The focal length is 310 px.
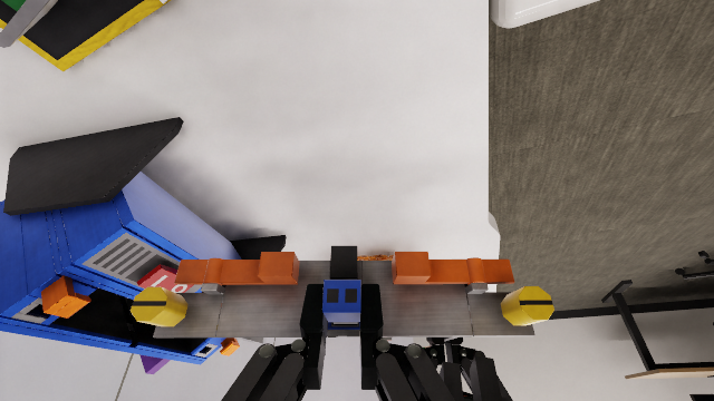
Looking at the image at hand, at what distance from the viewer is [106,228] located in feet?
0.623

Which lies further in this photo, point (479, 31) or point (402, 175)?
point (402, 175)

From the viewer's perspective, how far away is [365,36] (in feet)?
0.602

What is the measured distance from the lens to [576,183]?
1.551 metres

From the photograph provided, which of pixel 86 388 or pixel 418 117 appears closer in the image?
pixel 418 117

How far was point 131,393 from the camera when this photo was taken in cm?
49.9

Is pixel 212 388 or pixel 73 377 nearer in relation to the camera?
pixel 73 377

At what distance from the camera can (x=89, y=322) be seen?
223 millimetres

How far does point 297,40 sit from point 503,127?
123.6 cm

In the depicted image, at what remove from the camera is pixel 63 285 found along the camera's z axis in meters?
0.177

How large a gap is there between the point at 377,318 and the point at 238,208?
274mm

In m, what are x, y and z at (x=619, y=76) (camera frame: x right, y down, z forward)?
(0.887, -0.420, 1.046)

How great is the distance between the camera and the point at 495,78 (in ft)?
3.446

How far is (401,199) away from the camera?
0.330 meters

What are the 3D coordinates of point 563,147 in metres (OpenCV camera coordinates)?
(0.892, -0.228, 1.335)

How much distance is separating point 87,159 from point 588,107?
1.445 m

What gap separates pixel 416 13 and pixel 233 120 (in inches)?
5.89
